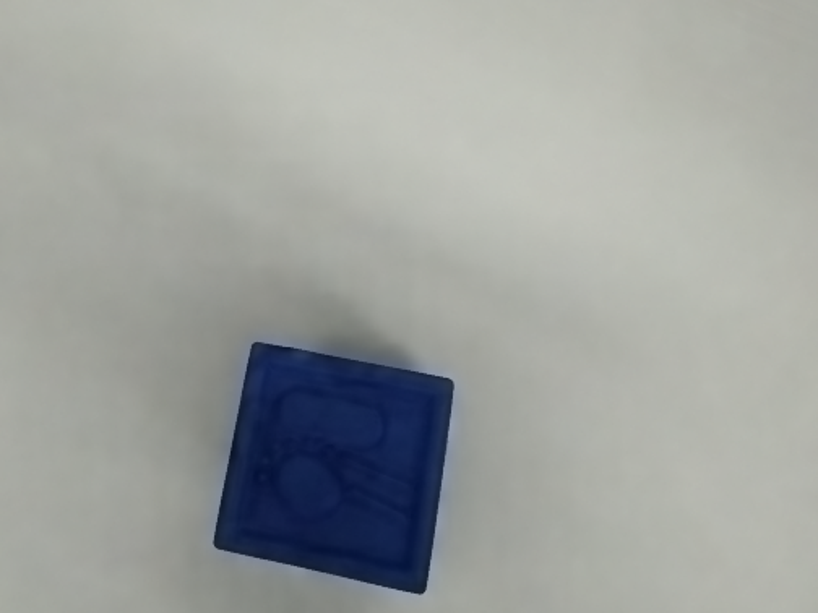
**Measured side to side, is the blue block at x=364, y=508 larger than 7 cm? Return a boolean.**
false

